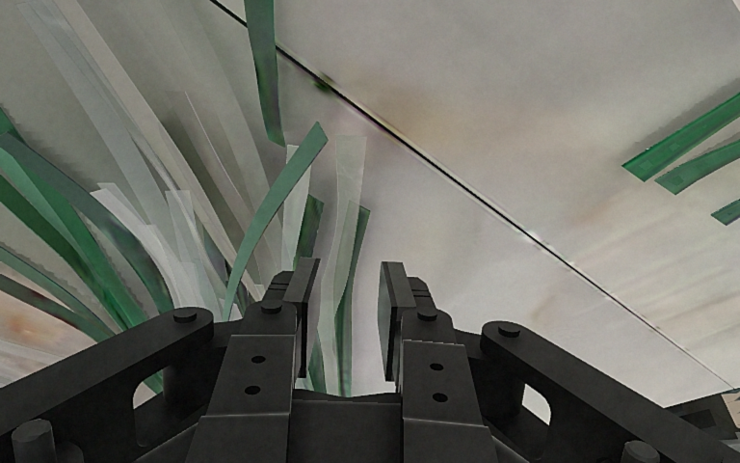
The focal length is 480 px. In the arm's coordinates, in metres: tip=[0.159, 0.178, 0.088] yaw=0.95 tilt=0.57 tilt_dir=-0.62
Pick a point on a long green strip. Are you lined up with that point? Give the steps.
Long green strip: pixel (311, 227)
Where the gripper would land: (354, 202)
Gap right in the picture ≈ -0.017 m
Gap up in the picture ≈ -0.021 m
Picture right, in the arm's axes = (cos(yaw), sin(yaw)) = (cos(0.95), sin(0.95)) = (0.582, 0.813)
Picture up, in the arm's axes = (-sin(yaw), cos(yaw)) = (-0.813, 0.582)
Move = gap right × picture right + gap up × picture up = -0.017 × (0.582, 0.813) + (-0.021) × (-0.813, 0.582) = (0.007, -0.026) m
New position = tip + move = (0.159, 0.178) + (0.007, -0.026) = (0.166, 0.152) m
Length of the move = √(0.007² + (-0.026)²) = 0.027 m
Lined up (within 0.02 m)? 0.027 ≥ 0.02, so no
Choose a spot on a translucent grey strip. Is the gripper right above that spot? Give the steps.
Translucent grey strip: pixel (189, 29)
Where the gripper would land: (354, 202)
Gap right in the picture ≈ -0.053 m
Gap up in the picture ≈ 0.055 m
Picture right, in the arm's axes = (cos(yaw), sin(yaw)) = (cos(0.95), sin(0.95)) = (0.582, 0.813)
Picture up, in the arm's axes = (-sin(yaw), cos(yaw)) = (-0.813, 0.582)
Move = gap right × picture right + gap up × picture up = -0.053 × (0.582, 0.813) + 0.055 × (-0.813, 0.582) = (-0.076, -0.011) m
New position = tip + move = (0.159, 0.178) + (-0.076, -0.011) = (0.083, 0.167) m
Length of the move = √((-0.076)² + (-0.011)²) = 0.077 m
Lined up (within 0.02 m)? 0.077 ≥ 0.02, so no
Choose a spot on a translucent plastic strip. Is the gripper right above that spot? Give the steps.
Translucent plastic strip: pixel (345, 242)
Where the gripper would land: (354, 202)
Gap right in the picture ≈ -0.003 m
Gap up in the picture ≈ -0.023 m
Picture right, in the arm's axes = (cos(yaw), sin(yaw)) = (cos(0.95), sin(0.95)) = (0.582, 0.813)
Picture up, in the arm's axes = (-sin(yaw), cos(yaw)) = (-0.813, 0.582)
Move = gap right × picture right + gap up × picture up = -0.003 × (0.582, 0.813) + (-0.023) × (-0.813, 0.582) = (0.017, -0.016) m
New position = tip + move = (0.159, 0.178) + (0.017, -0.016) = (0.176, 0.162) m
Length of the move = √(0.017² + (-0.016)²) = 0.023 m
Lined up (within 0.02 m)? 0.023 ≥ 0.02, so no
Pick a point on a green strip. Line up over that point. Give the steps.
Green strip: pixel (274, 204)
Where the gripper would land: (354, 202)
Gap right in the picture ≈ -0.029 m
Gap up in the picture ≈ 0.000 m
Picture right, in the arm's axes = (cos(yaw), sin(yaw)) = (cos(0.95), sin(0.95)) = (0.582, 0.813)
Picture up, in the arm's axes = (-sin(yaw), cos(yaw)) = (-0.813, 0.582)
Move = gap right × picture right + gap up × picture up = -0.029 × (0.582, 0.813) + 0.000 × (-0.813, 0.582) = (-0.017, -0.024) m
New position = tip + move = (0.159, 0.178) + (-0.017, -0.024) = (0.142, 0.154) m
Length of the move = √((-0.017)² + (-0.024)²) = 0.029 m
Lined up already (within 0.02 m)? 0.029 ≥ 0.02, so no
